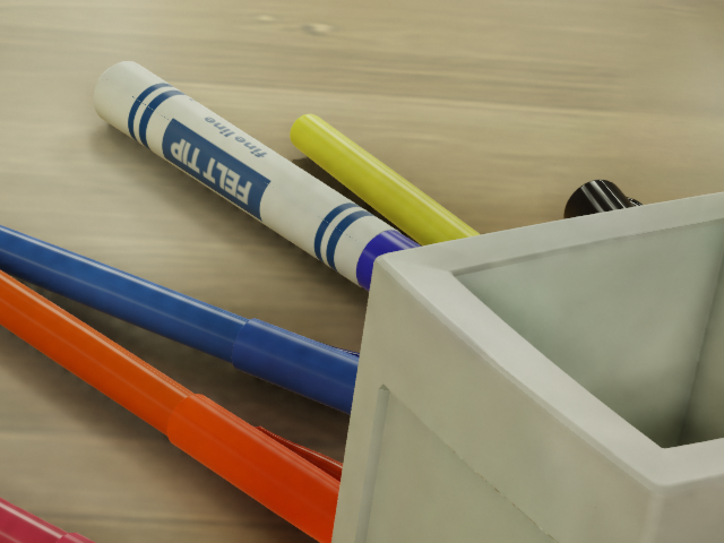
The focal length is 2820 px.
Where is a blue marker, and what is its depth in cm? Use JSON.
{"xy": [199, 330], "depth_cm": 54.9}
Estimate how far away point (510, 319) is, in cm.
40.8
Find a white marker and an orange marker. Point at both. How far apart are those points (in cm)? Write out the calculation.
White marker: pixel (251, 162), depth ≈ 60.4 cm
Orange marker: pixel (153, 385), depth ≈ 52.3 cm
Offset in the image plane ≈ 4.7 cm
Depth offset = 60.4 - 52.3 = 8.1 cm
Distance = √(offset in the image plane² + depth offset²) = √(4.7² + 8.1²) = 9.4 cm
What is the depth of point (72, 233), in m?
0.595
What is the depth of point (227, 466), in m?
0.508
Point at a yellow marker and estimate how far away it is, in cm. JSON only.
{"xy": [358, 174], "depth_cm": 61.8}
